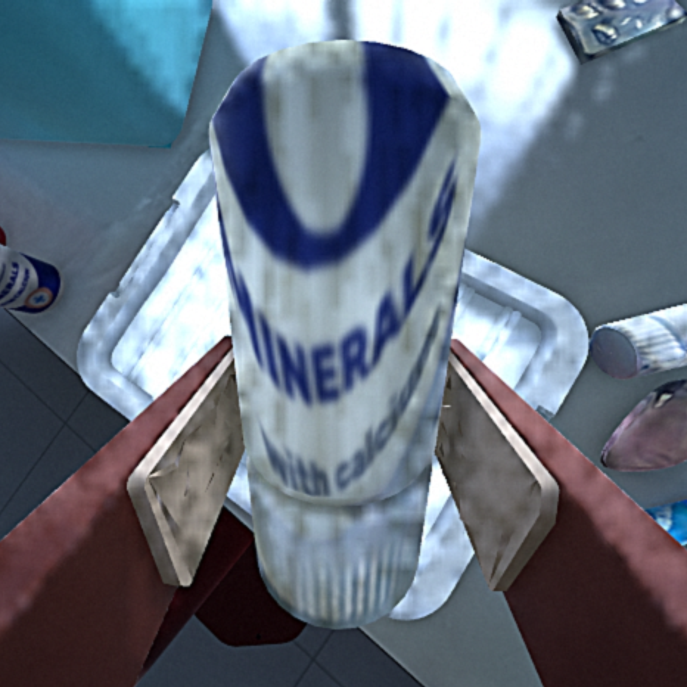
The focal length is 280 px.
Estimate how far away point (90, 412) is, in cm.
106.7
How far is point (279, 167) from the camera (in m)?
0.03
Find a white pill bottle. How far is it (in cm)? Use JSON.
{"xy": [323, 158], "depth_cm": 3.0}
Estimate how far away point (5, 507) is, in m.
1.07
